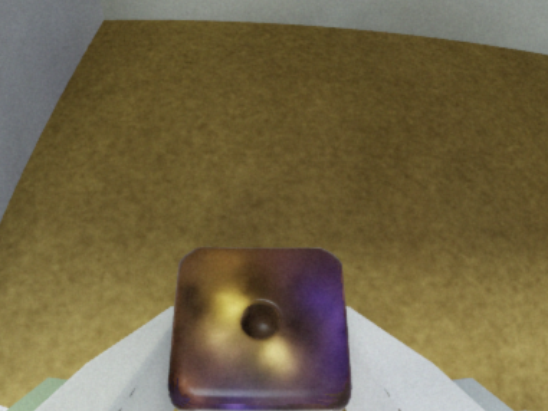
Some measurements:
(1) Pick the nearer of the spot at (163, 174) and the spot at (253, 358).
Solution: The spot at (253, 358)
(2) Depth estimate for the spot at (61, 95), please.
Solution: Around 29.8 centimetres
(3) How much distance lies between the spot at (446, 115) and the spot at (61, 95), point to point?
Solution: Around 27.0 centimetres
